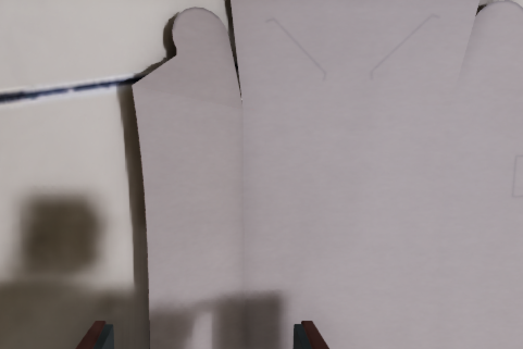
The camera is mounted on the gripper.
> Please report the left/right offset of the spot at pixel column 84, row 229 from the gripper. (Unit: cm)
It's 5.2 centimeters left.
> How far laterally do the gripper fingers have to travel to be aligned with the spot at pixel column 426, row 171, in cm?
9.2 centimeters right to line up with the spot at pixel column 426, row 171.
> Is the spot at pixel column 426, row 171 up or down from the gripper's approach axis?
In the end effector's frame, the vertical direction toward the spot at pixel column 426, row 171 is up.
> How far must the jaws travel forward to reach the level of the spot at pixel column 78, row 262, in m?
0.021 meters.
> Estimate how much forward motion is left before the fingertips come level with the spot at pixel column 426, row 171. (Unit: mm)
20 millimeters.
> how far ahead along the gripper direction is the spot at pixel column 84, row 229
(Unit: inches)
0.8 inches ahead.
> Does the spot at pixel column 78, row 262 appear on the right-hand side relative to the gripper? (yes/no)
No.
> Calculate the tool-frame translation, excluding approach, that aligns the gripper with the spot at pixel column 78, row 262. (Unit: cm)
In the tool frame, pointing the fingers straight at the spot at pixel column 78, row 262 calls for a shift of 5.5 centimeters left and 2.4 centimeters up.
